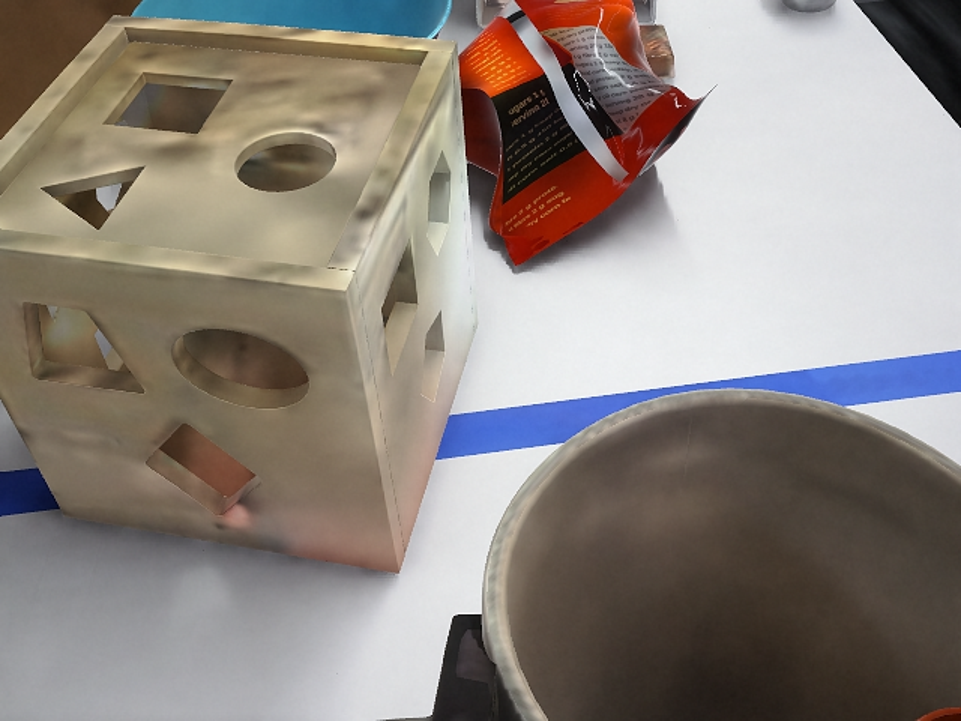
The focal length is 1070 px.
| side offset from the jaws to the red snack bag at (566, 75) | 0.018 m to the left |
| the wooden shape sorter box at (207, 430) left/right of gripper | left |
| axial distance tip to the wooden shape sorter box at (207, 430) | 0.193 m |
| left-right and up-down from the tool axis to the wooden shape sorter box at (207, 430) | 0.143 m to the left and 0.014 m down |
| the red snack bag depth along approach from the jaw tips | 0.385 m |
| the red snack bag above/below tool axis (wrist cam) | 0.118 m up |
